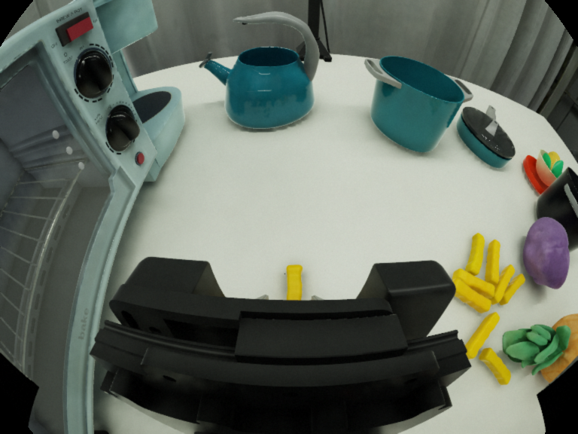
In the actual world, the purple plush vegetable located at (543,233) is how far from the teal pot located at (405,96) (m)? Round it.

0.22 m.

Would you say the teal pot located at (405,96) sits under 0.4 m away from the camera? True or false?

True.

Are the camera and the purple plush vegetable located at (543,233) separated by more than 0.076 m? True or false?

True.

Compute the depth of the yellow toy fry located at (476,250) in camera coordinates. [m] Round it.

0.17 m.

